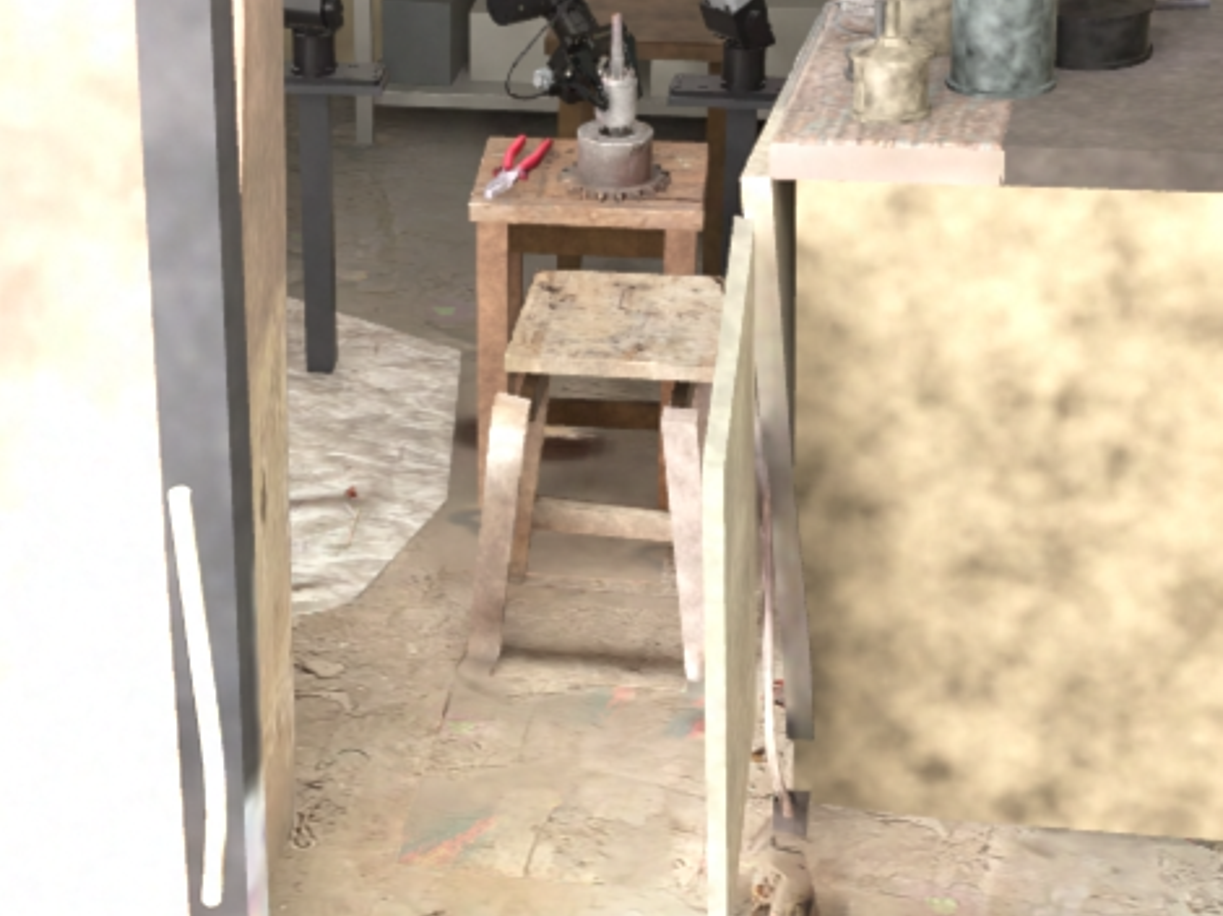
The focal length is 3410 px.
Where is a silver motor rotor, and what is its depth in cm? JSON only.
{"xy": [625, 92], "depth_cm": 447.8}
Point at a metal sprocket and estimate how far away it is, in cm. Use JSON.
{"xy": [610, 178], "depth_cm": 452.1}
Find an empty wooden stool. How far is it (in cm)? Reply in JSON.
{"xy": [568, 318], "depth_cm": 419.3}
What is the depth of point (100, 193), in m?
3.418
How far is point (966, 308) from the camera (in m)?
3.690
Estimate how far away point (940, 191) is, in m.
3.635
